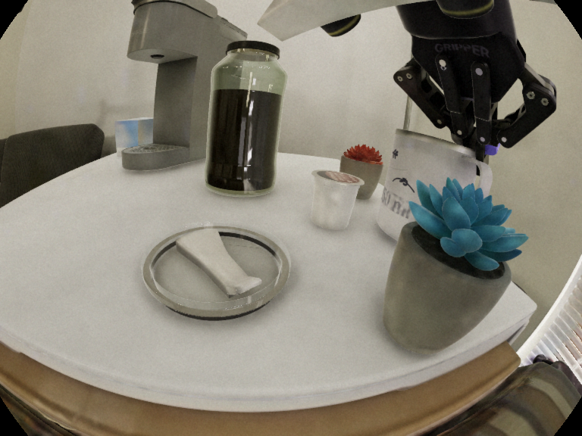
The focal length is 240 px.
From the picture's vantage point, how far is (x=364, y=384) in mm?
81

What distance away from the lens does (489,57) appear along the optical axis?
0.256 ft

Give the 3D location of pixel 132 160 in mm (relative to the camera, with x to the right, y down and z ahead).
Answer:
(-250, -90, 305)

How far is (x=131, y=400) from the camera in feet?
0.247

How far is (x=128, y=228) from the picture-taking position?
164mm

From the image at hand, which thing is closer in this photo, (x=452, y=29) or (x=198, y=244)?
(x=452, y=29)

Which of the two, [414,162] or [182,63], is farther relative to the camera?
[182,63]

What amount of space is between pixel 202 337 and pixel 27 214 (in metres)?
0.268

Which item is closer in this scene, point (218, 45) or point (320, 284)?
point (320, 284)

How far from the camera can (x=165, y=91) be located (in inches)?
14.00

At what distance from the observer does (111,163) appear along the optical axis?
1.194 feet

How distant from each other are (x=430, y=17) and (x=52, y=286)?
260mm

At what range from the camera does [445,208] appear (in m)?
0.073

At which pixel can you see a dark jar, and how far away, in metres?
[254,111], 0.224 metres

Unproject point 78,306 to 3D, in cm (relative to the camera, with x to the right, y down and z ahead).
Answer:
(-11.4, 4.8, 8.3)

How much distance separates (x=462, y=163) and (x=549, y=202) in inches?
18.90

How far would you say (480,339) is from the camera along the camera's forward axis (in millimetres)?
97

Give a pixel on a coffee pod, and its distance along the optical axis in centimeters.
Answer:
(336, 211), 20.4 centimeters

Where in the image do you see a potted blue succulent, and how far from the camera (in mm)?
(453, 255), 73 mm

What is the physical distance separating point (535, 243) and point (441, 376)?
0.536 m
